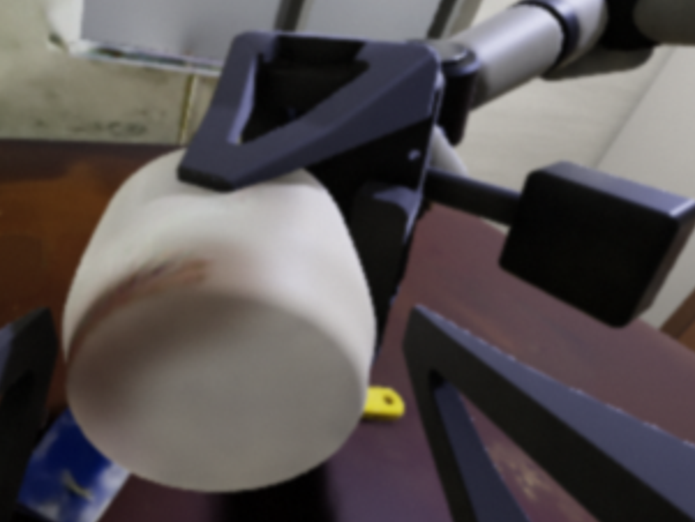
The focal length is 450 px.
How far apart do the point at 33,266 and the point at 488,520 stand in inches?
21.24

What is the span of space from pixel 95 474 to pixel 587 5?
1.775 ft

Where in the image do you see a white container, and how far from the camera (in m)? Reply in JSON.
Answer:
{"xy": [273, 384], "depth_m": 0.093}

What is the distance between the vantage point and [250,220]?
0.09 m

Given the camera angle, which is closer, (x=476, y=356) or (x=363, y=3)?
(x=476, y=356)

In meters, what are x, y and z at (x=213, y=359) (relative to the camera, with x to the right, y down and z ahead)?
(-0.027, 0.019, 0.085)

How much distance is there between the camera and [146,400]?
8.8 centimetres

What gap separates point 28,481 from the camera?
0.984 feet

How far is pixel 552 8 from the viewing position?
383 millimetres

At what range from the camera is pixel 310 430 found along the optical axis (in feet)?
0.34

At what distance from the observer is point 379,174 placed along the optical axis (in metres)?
0.18

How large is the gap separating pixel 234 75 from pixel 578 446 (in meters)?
0.11

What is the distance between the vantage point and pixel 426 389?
0.382ft

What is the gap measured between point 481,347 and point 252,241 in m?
0.05

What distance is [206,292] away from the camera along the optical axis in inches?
3.04

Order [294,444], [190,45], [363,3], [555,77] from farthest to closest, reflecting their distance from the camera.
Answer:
[363,3], [190,45], [555,77], [294,444]

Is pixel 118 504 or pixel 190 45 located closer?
pixel 118 504

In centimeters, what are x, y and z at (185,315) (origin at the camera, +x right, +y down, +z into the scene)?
(-3.0, 1.0, 7.8)
